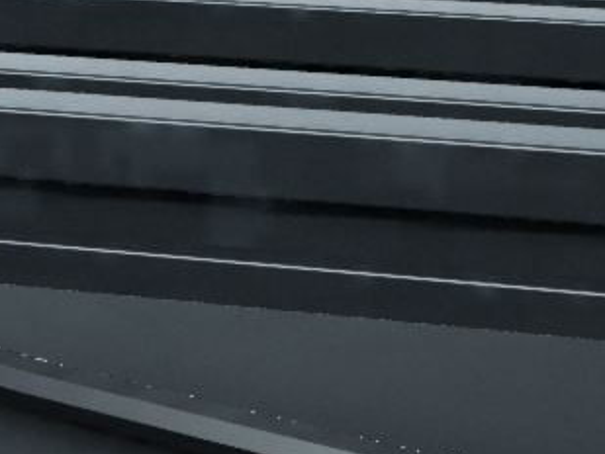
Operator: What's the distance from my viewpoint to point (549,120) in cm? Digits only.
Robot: 27.2
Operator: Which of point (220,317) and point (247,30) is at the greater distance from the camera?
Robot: point (247,30)
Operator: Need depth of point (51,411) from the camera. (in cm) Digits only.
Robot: 22.5
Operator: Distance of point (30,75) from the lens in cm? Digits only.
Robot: 28.5
